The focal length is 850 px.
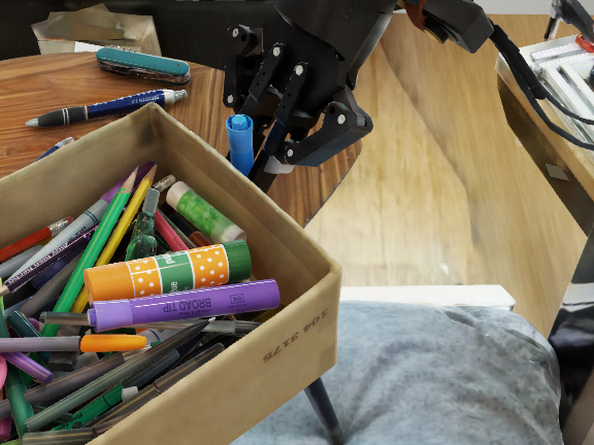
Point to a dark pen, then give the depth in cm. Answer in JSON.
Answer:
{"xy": [120, 374], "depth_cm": 50.5}

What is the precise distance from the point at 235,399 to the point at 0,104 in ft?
1.328

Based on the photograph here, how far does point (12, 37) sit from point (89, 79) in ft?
4.202

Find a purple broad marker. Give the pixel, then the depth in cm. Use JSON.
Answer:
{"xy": [269, 292], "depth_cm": 54.0}

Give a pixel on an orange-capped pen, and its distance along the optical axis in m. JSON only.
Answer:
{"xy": [12, 343], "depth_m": 0.506}

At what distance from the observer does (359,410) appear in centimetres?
111.4

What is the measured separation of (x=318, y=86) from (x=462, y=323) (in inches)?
28.55

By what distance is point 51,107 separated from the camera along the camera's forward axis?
0.764 metres

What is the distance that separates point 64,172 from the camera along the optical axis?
23.03 inches

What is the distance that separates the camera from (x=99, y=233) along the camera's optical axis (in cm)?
57.5

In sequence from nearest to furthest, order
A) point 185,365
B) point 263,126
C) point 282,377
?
1. point 185,365
2. point 282,377
3. point 263,126

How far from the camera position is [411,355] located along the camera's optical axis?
1156 mm

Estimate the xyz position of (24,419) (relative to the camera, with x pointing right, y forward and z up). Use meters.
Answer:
(-0.158, 0.499, -0.115)

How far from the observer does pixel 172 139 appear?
61.0cm

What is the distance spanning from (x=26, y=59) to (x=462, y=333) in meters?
0.699

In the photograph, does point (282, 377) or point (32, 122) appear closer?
point (282, 377)

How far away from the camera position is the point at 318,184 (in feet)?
2.296

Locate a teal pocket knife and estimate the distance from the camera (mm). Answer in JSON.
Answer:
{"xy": [120, 66], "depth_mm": 783}

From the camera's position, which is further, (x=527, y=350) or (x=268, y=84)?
(x=527, y=350)

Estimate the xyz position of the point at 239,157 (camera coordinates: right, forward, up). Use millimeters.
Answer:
(-40, 591, 45)

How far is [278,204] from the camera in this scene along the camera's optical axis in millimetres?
686
